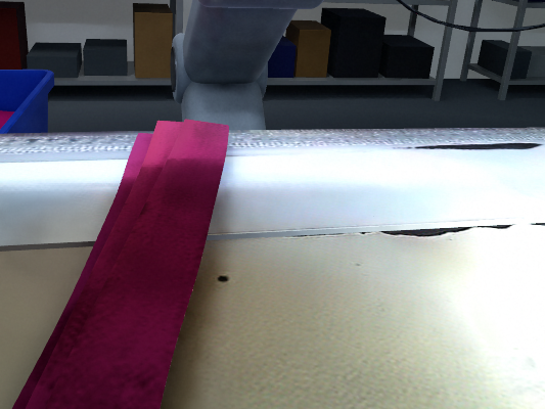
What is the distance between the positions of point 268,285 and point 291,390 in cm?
4.5

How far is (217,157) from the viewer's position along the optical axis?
0.849ft

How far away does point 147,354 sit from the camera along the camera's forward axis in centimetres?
14.4

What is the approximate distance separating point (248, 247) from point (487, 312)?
82 mm

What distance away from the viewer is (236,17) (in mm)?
918

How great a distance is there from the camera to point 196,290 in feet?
0.622

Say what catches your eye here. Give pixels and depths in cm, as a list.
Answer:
- magenta fabric strips (129, 385): 13.4 cm
- blue plastic crate (25, 104): 78.9 cm

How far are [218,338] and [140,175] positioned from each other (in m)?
0.094

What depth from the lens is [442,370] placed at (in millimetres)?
167

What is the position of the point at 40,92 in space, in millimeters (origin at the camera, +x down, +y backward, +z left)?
(-172, -859, 356)

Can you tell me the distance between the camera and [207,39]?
99.6 cm

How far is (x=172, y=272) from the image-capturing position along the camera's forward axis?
0.575 feet

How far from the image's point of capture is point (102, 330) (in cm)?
14.9

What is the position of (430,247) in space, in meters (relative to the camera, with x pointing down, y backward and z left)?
(0.016, -0.226, -0.059)
